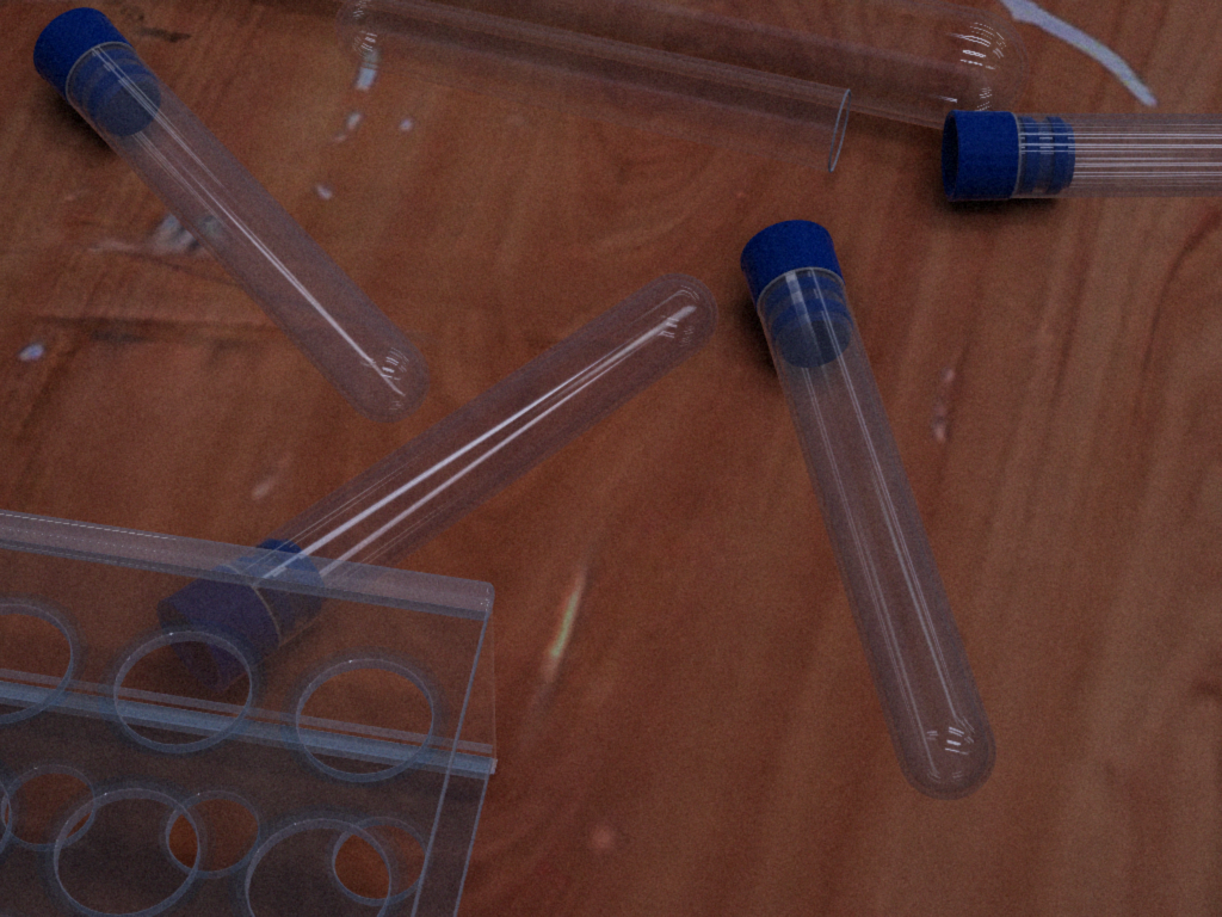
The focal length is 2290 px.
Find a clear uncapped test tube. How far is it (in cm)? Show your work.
Pixel: (363, 25)
Edges: (334, 25), (844, 131)
Apparent size = √((844 - 334)² + (131 - 25)²) = 521 px
Physical size ≈ 7.6 cm
Depth = focal length × physical size / apparent size = 2290 × 7.6 / 521 = 33.4 cm
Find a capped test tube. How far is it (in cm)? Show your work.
Pixel: (113, 102)
Edges: (217, 262), (280, 204)
Apparent size = √((280 - 217)² + (262 - 204)²) = 86 px
Physical size ≈ 1.2 cm
Depth = focal length × physical size / apparent size = 2290 × 1.2 / 86 = 32.0 cm
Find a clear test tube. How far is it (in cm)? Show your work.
Pixel: (1130, 142)
Edges: (1115, 113), (1115, 197)
Apparent size = 197 - 113 = 84 px
Physical size ≈ 1.2 cm
Depth = focal length × physical size / apparent size = 2290 × 1.2 / 84 = 32.7 cm
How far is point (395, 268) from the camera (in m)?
0.317
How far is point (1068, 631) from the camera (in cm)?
28.0
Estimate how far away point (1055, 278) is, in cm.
31.8
